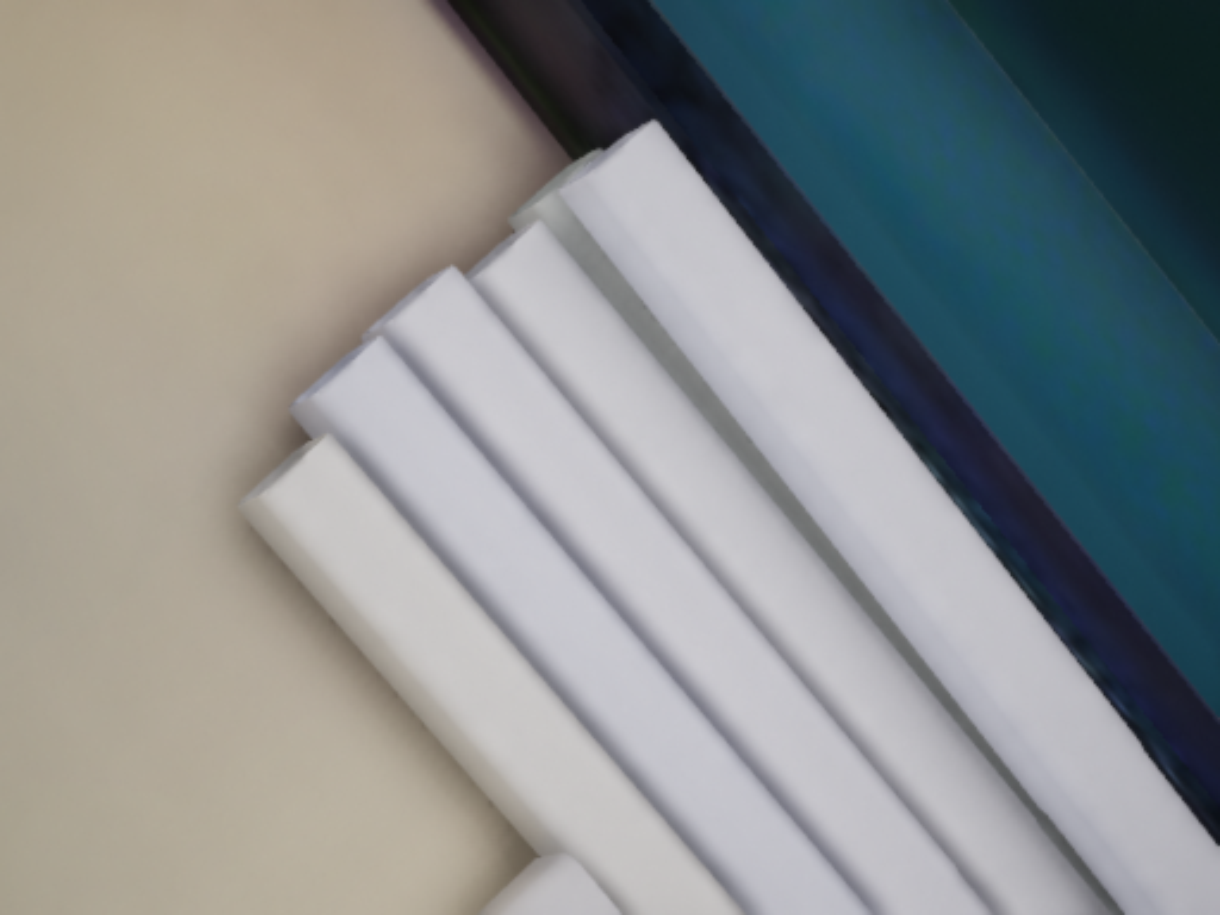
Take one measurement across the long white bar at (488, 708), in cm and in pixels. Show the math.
Real span: about 2.1 cm
Edges: (445, 746), (534, 669)
Apparent span = sqrt((534 - 445)^2 + (746 - 669)^2) = 118 px
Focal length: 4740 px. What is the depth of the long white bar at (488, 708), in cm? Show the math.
Distance = focal length * real span / apparent span = 4740 * 2.1 / 118 = 84.4 cm
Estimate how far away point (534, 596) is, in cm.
82.8
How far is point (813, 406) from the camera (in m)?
0.832
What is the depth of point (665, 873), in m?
0.830
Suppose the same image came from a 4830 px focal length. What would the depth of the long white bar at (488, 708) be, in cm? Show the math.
Distance = focal length * real span / apparent span = 4830 * 2.1 / 118 = 86.0 cm
